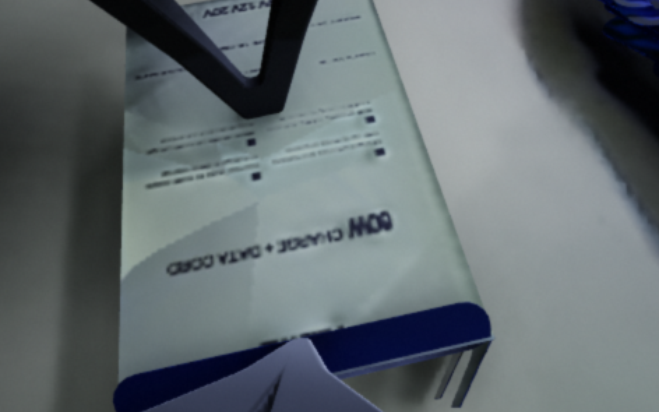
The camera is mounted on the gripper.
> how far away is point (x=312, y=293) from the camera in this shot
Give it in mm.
118 mm from the camera.
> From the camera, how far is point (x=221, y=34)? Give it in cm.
Around 16 cm.
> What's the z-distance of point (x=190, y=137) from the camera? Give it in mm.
That's 144 mm.
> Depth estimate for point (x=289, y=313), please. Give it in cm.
12 cm from the camera.
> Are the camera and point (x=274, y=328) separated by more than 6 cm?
yes
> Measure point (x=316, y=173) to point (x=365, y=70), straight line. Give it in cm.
It's about 5 cm.
